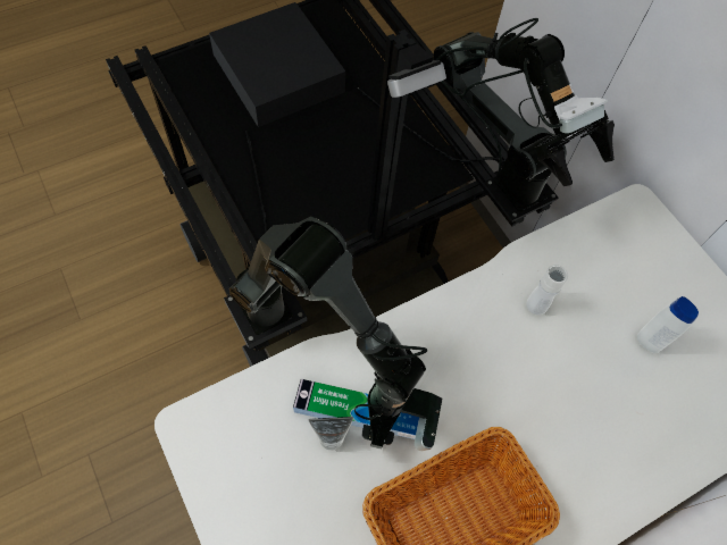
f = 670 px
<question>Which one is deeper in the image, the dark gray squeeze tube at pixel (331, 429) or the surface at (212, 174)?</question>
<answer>The surface at (212, 174).</answer>
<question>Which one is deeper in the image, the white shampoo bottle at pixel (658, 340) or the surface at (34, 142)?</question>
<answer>The surface at (34, 142).</answer>
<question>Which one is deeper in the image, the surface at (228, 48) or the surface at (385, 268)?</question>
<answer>The surface at (385, 268).</answer>
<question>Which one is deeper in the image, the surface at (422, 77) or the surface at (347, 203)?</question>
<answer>The surface at (347, 203).</answer>
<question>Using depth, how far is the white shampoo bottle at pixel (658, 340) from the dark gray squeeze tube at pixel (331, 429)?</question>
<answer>Around 2.2 feet, point to point.</answer>
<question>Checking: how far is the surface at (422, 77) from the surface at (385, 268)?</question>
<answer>Roughly 3.5 feet in a straight line.</answer>
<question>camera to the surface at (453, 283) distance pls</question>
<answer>4.6 feet, roughly.</answer>
